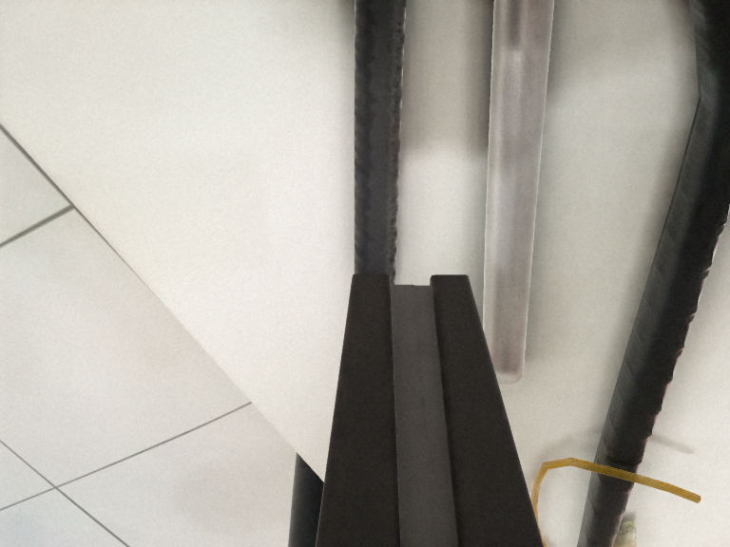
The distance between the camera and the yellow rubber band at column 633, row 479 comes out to 16.8 cm.
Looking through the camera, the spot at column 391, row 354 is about 8.3 cm away.
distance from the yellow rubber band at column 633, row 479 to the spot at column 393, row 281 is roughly 7.3 cm
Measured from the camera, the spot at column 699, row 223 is 13.1 cm away.
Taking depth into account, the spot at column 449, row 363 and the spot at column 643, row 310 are 8.2 cm apart.
